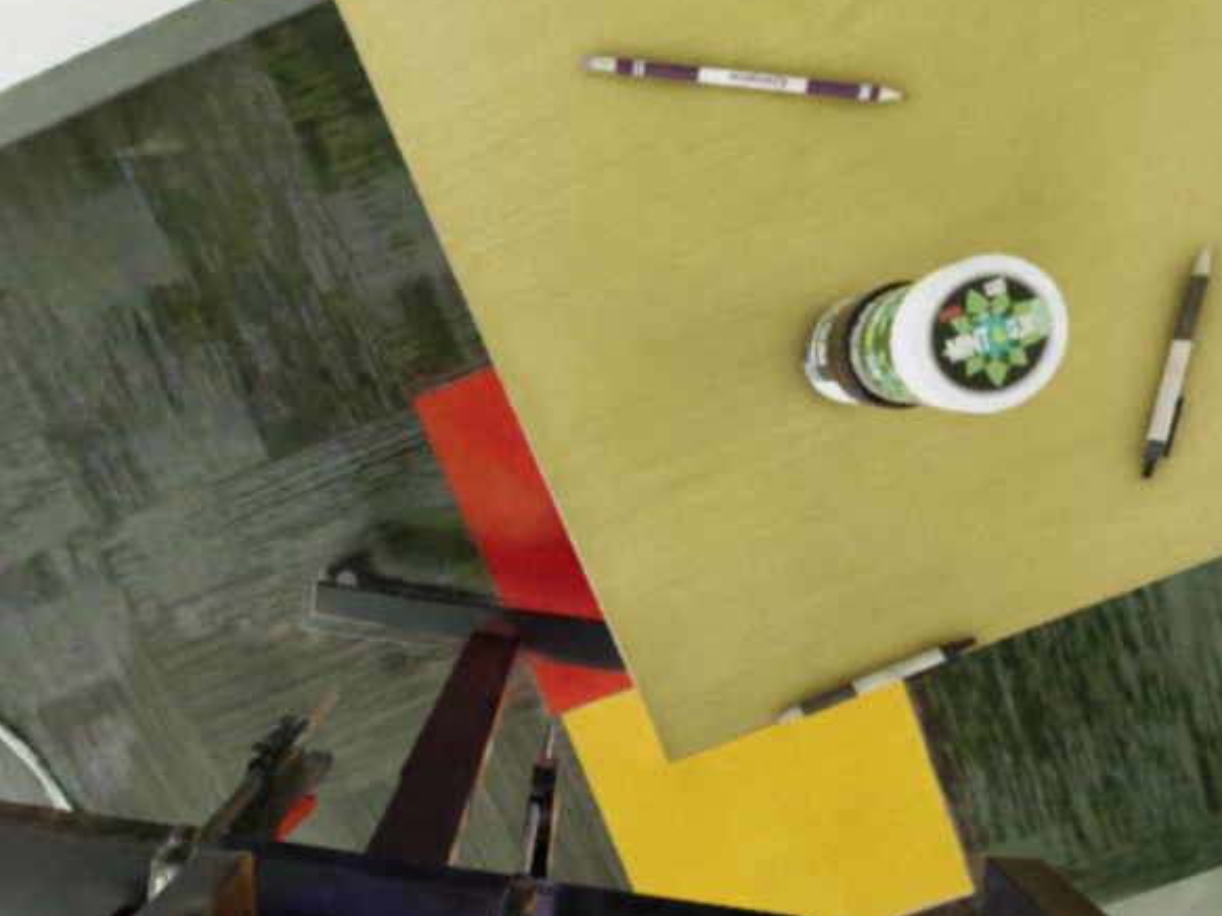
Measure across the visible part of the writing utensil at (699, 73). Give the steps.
Actual size ~ 18.9 cm
Edges: (582, 61), (909, 96)
Size in pixels = sqrt((909 - 582)**2 + (96 - 61)**2) = 329 px
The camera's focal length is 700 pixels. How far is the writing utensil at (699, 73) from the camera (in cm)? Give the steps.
Distance = focal length * actual size / size in pixels = 700 * 18.9 / 329 = 40.2 cm
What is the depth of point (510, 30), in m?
0.402
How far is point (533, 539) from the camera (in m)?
1.217
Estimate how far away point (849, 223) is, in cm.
41.8
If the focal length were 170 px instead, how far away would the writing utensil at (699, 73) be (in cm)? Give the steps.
Distance = focal length * actual size / size in pixels = 170 * 18.9 / 329 = 9.8 cm
